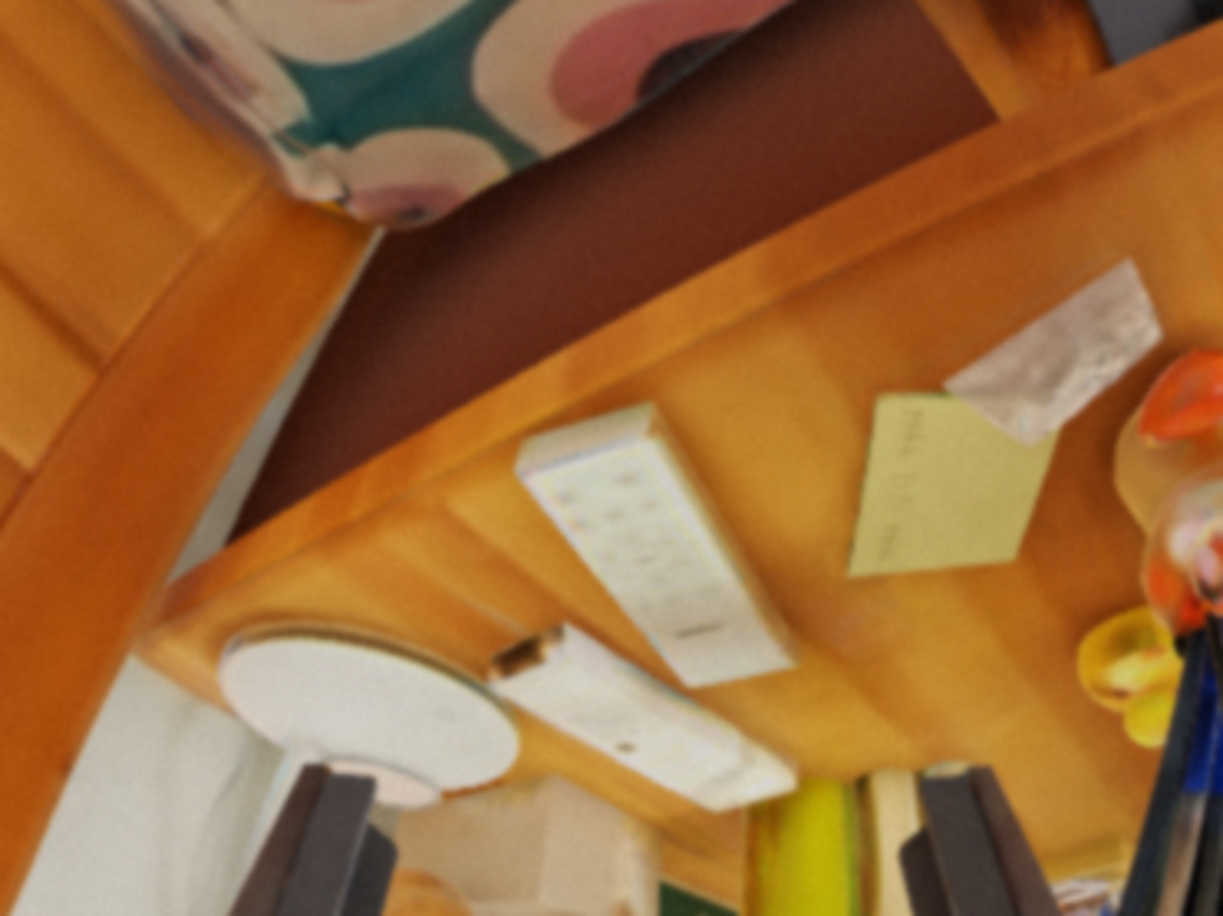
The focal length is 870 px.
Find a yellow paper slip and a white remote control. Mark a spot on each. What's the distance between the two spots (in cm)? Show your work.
Yellow paper slip: at (954, 512), depth ≈ 26.4 cm
White remote control: at (614, 522), depth ≈ 26.0 cm
Offset across the image ≈ 10.6 cm
Depth offset = 26.4 − 26.0 = 0.4 cm
Distance = √(offset across the image² + depth offset²) = √(10.6² + 0.4²) = 10.6 cm
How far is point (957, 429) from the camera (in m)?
0.240
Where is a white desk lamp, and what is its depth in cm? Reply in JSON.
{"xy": [417, 710], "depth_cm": 35.7}
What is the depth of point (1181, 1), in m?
0.705
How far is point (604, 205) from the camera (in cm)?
40.6
